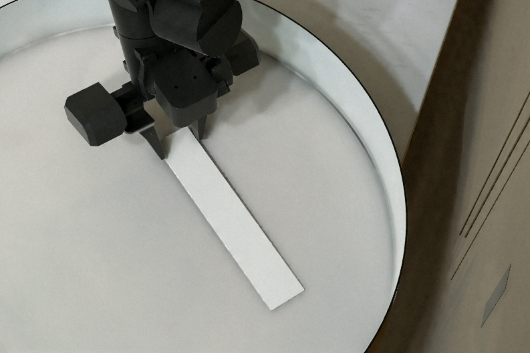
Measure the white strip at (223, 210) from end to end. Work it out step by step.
Real span ≈ 20.6 cm
Edge pixels: (169, 135), (288, 300)
Span in the image = √((288 − 169)² + (300 − 135)²) = 203 px
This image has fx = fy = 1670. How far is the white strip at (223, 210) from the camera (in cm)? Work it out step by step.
Depth = focal length × real span ÷ span in the image = 1670 × 20.6 ÷ 203 = 169.5 cm
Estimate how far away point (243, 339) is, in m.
1.547
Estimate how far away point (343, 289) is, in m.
1.573
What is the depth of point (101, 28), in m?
1.718
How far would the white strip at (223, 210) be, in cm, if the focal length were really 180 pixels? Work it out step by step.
Depth = focal length × real span ÷ span in the image = 180 × 20.6 ÷ 203 = 18.3 cm
